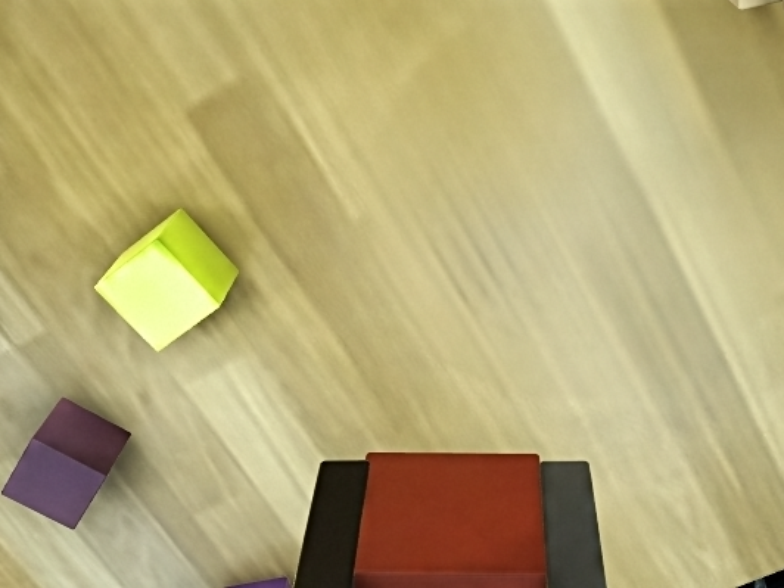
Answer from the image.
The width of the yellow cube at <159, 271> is 1.4 inches.
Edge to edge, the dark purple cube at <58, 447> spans 1.0 inches.
